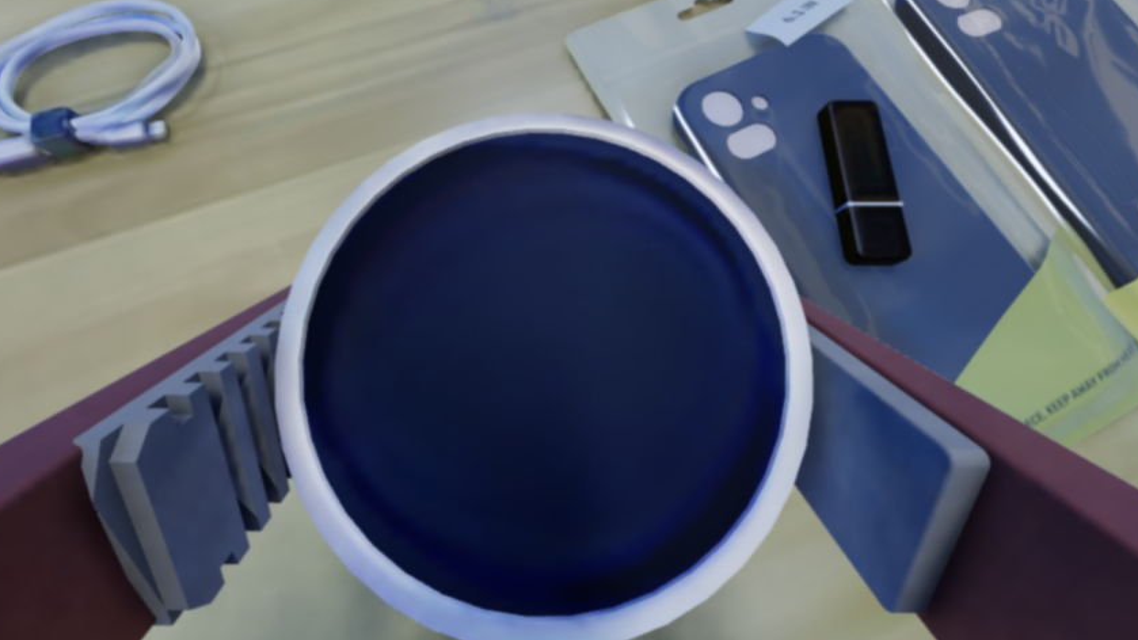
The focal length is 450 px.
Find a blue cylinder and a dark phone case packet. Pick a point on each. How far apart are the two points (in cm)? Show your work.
Blue cylinder: pixel (632, 434), depth ≈ 4.8 cm
Dark phone case packet: pixel (1023, 3), depth ≈ 17.5 cm
Offset across the image ≈ 22.0 cm
Depth offset = 17.5 - 4.8 = 12.7 cm
Total distance = √(offset across the image² + depth offset²) = √(22.0² + 12.7²) = 25.4 cm
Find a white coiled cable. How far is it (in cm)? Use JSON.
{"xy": [53, 133], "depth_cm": 15.3}
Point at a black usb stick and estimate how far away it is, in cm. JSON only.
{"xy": [872, 179], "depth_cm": 14.5}
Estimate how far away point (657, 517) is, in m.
0.05
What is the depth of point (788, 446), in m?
0.05
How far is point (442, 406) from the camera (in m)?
0.05
